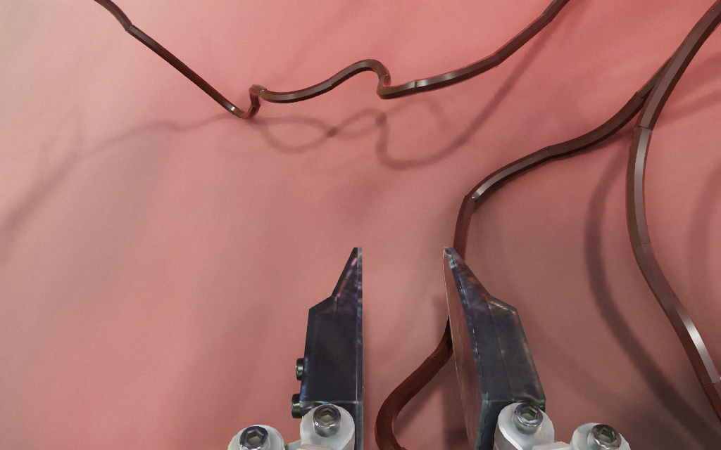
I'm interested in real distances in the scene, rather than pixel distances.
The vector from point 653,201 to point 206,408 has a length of 7.0 inches.
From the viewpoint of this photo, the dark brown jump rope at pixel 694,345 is 5.0 inches away.
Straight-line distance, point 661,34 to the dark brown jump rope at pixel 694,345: 4.6 inches.
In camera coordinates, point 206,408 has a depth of 8.9 inches.
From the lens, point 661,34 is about 7.6 inches away.
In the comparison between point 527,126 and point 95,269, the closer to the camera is point 527,126.
